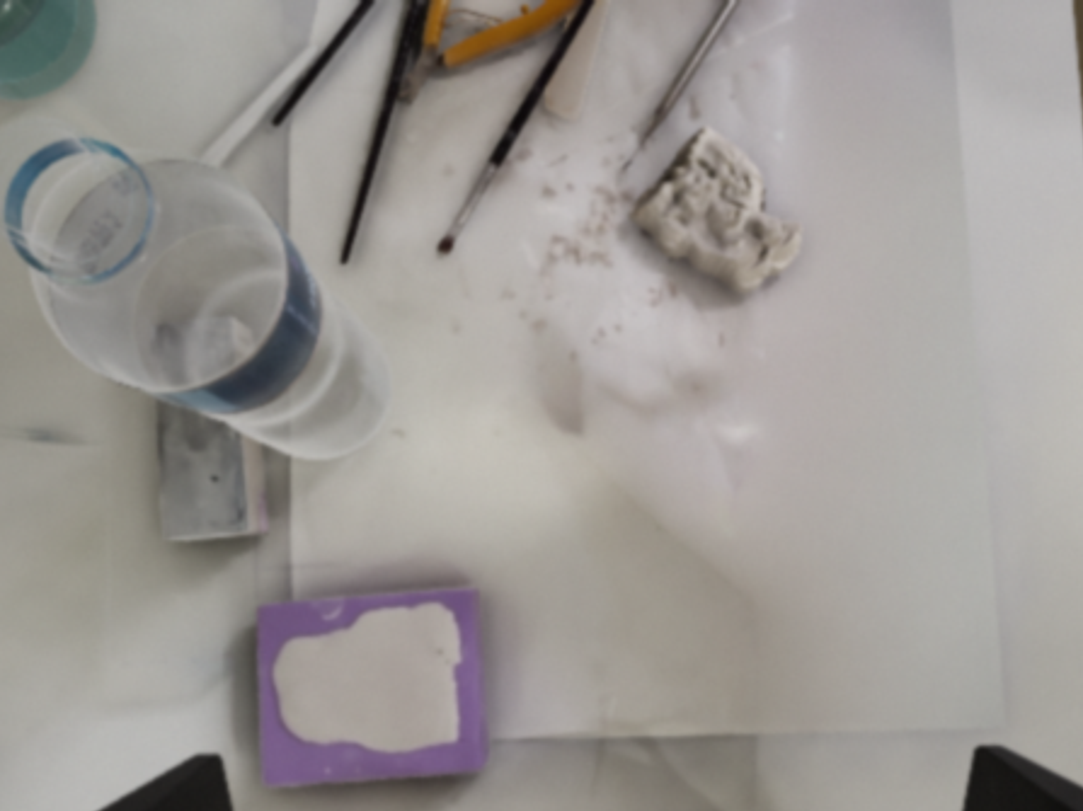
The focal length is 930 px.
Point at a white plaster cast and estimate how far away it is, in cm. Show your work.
Pixel: (335, 700)
Edge pixels: (276, 693), (452, 673)
Apparent size = √((452 − 276)² + (693 − 673)²) = 177 px
Real size ≈ 7.3 cm
Distance = focal length × real size ÷ apparent size = 930 × 7.3 ÷ 177 = 38.4 cm
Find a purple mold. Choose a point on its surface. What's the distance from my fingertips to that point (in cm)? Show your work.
Where the fingertips would meet: at (595, 790), depth ≈ 11.4 cm
Purple mold: at (284, 758), depth ≈ 38.0 cm
Forward = object depth − fingertip depth = 38.0 − 11.4 = 26.6 cm
Right of the fingertips ≈ -11.5 cm
Down from the fingertips ≈ 7.4 cm
Straight-line distance = √(forward² + right² + down²) = √(26.6² + (-11.5)² + 7.4²) = 29.9 cm
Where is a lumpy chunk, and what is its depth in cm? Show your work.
Pixel: (706, 219)
Edge pixels: (666, 172), (784, 271)
Apparent size = √((784 − 666)² + (271 − 172)²) = 154 px
Real size ≈ 6.6 cm
Distance = focal length × real size ÷ apparent size = 930 × 6.6 ÷ 154 = 39.9 cm
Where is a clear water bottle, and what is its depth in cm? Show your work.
Pixel: (219, 291)
Edge pixels: (139, 389), (230, 174)
Apparent size = √((230 − 139)² + (389 − 174)²) = 233 px
Real size ≈ 5.9 cm
Distance = focal length × real size ÷ apparent size = 930 × 5.9 ÷ 233 = 23.5 cm
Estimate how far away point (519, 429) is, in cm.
40.9
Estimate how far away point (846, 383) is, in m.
0.407
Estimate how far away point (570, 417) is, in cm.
40.9
